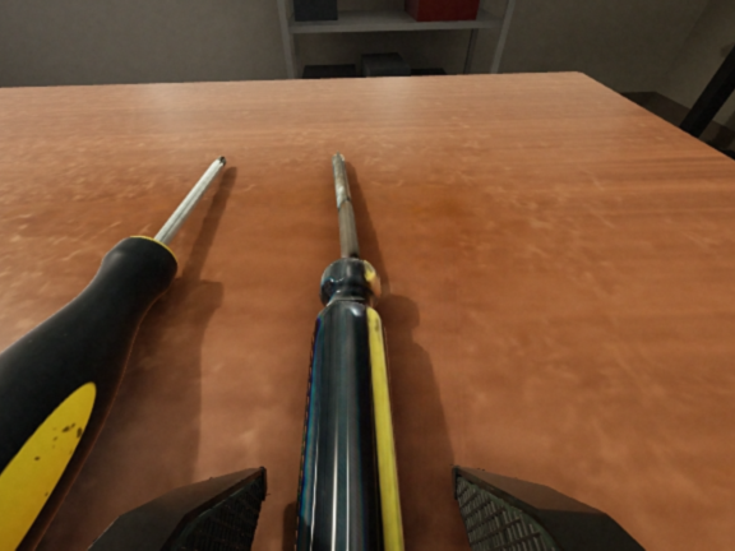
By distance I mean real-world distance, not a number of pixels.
Pixel column 391, row 208 and pixel column 650, row 171 are 12 cm apart.
The photo places pixel column 63, row 379 at a depth of 6 cm.
The distance from the camera to pixel column 391, row 208 is 13 cm.
Between pixel column 650, row 171 and pixel column 494, row 461, the greater distance from the camera belongs to pixel column 650, row 171.
